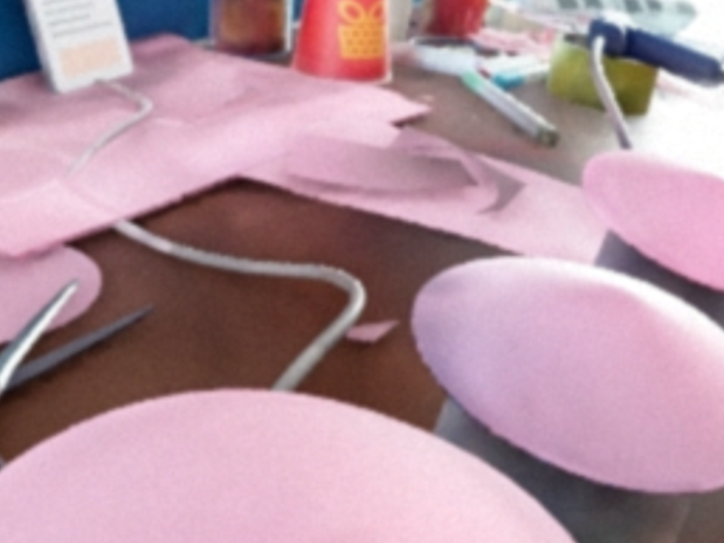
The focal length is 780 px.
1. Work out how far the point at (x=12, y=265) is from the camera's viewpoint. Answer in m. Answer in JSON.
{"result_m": 0.288}
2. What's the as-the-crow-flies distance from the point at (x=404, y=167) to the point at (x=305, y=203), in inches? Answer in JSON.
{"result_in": 2.5}
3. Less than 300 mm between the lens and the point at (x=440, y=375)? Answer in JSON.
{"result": true}
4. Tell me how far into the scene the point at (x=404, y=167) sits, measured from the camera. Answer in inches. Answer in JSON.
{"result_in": 15.8}
